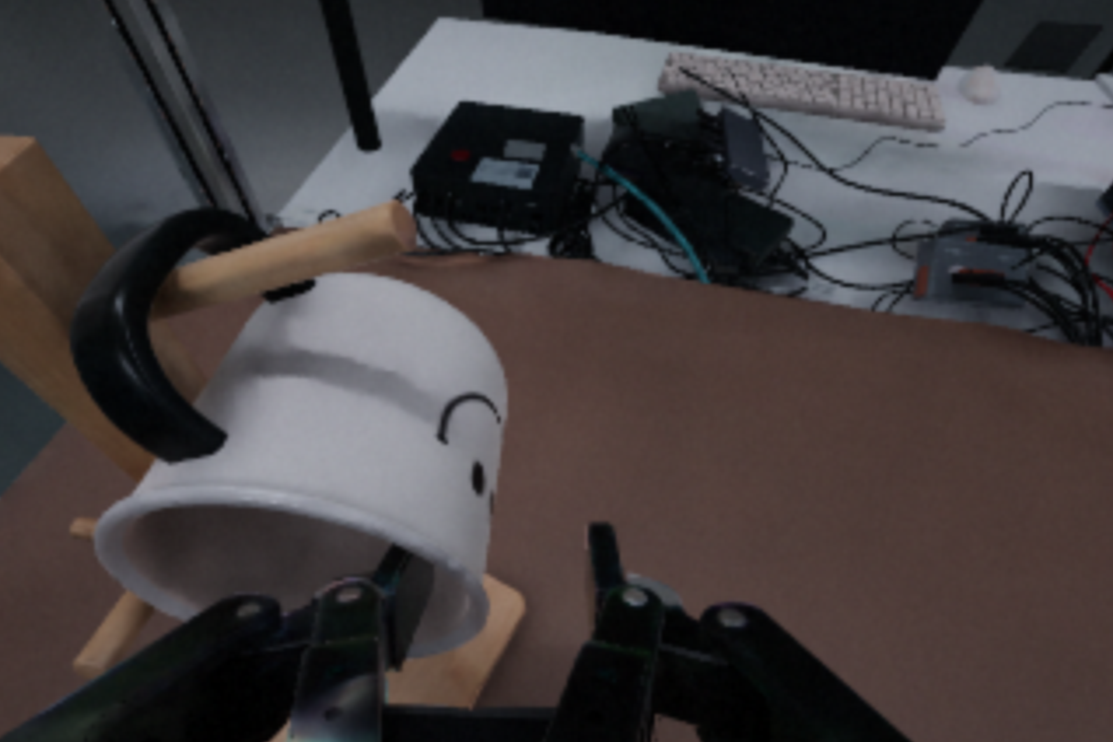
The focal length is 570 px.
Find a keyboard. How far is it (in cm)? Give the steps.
Position in the image: (845, 92)
Edge pixels: (661, 70), (940, 109)
Span in pixels = √((940 − 661)² + (109 − 70)²) = 282 px
Actual span ≈ 42.5 cm
Depth = focal length × actual span / span in pixels = 570 × 42.5 / 282 = 85.9 cm
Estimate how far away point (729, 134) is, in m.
0.765
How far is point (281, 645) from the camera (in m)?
0.109
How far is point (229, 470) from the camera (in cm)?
11.8
